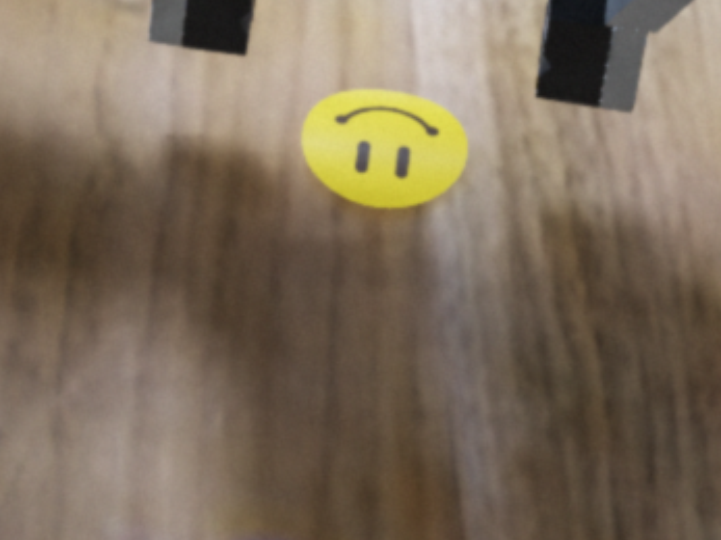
1. Tell me how far into the scene the yellow smiley-face sticker at (383, 171) sits, measured from the camera. Give it in millimetres. Use a full sentence.
The yellow smiley-face sticker at (383, 171) has a depth from the camera of 761 mm.
2. How far off is the spot at (634, 138) from whoever took this picture? Give it in millimetres. Use a full sentence.
The estimated depth of the spot at (634, 138) from the camera is 774 mm.
3. How far back from the lens is the spot at (472, 100)? Give it in millimetres. Use a full sentence.
The spot at (472, 100) has a depth from the camera of 776 mm.
4. camera to the spot at (161, 208) distance pls
Give it in millimetres. Use a full sentence.
The image puts the spot at (161, 208) at a depth of 751 mm.
5. How far off is the spot at (192, 312) from whoever took this picture? Give it in millimetres. Use a full sentence.
The range from the camera to the spot at (192, 312) is 736 mm.
6. Need depth of the spot at (281, 214) from the camera. Give it in millimetres. Use a full sentence.
The spot at (281, 214) appears at a camera distance of 753 mm.
7. depth of the spot at (470, 316)
Give it in millimetres. Use a full sentence.
From the look of it, the spot at (470, 316) is 741 mm from the camera.
8. Work out how far the spot at (129, 115) is from the camera's viewpoint. Give it in millimetres. Use a full sentence.
In camera coordinates, the spot at (129, 115) has a depth of 766 mm.
